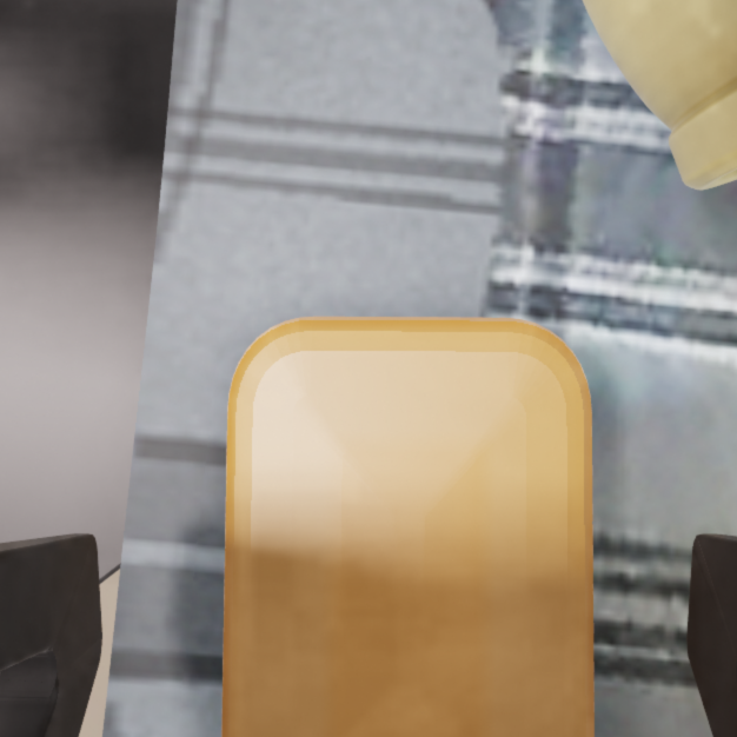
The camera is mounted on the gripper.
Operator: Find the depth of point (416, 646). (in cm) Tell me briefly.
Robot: That's 11.0 centimetres.
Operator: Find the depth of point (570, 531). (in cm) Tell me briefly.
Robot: That's 11.1 centimetres.
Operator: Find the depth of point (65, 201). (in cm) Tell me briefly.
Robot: That's 62.2 centimetres.
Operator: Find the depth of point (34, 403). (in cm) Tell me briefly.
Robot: That's 62.3 centimetres.
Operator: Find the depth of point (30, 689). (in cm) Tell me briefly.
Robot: That's 9.7 centimetres.
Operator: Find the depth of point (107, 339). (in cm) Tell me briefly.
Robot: That's 62.3 centimetres.
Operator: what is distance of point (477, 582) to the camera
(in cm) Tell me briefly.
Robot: Depth: 11.0 centimetres.
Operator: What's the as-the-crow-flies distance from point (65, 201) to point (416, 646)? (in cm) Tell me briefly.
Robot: 56.6 centimetres or so.
